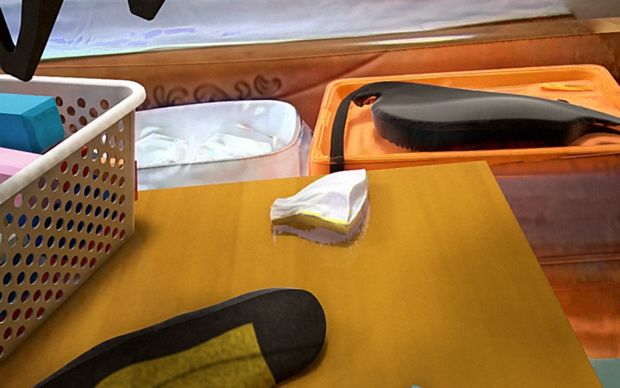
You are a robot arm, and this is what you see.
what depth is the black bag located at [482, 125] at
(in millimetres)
637
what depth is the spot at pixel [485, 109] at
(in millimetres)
671
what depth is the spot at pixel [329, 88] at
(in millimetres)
854
